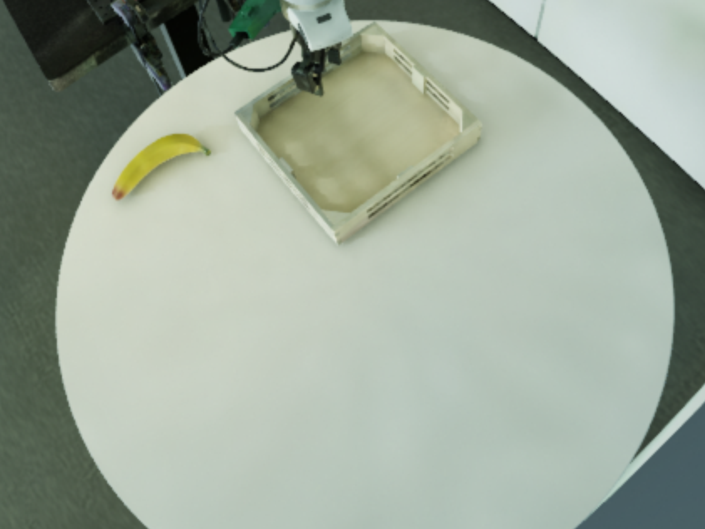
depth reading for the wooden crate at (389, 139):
117.6 centimeters
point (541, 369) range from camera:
102.4 centimeters
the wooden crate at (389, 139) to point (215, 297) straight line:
38.4 centimeters
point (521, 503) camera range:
95.7 centimeters
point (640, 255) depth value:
107.2 centimeters
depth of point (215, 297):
110.5 centimeters
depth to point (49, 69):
123.2 centimeters
